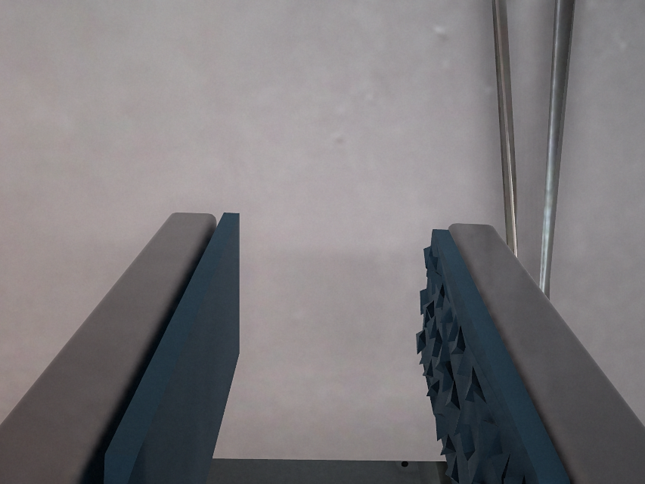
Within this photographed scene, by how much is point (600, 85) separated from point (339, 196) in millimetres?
51

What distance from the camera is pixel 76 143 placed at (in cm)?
13.6

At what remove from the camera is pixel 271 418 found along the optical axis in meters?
0.155

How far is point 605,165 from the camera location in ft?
0.446

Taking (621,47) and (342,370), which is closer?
(621,47)

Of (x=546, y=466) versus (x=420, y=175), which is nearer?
(x=546, y=466)

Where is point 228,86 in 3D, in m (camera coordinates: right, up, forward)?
(-0.017, 0.028, 0.132)

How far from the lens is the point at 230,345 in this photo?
3.55 inches

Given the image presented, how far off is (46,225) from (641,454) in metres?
0.121

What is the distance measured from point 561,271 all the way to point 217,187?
0.068m

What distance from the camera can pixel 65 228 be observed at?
0.142 m

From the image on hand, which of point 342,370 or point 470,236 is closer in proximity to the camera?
point 470,236

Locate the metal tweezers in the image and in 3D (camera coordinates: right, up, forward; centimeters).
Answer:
(561, 29), at (4.0, 3.5, 12.3)

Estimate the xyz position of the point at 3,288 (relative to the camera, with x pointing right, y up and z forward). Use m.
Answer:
(-0.063, -0.009, 0.146)

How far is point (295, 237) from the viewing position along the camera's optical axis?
0.142m

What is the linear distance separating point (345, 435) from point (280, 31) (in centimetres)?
8.3

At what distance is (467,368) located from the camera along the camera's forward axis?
0.067m

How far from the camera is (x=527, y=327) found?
0.065 meters
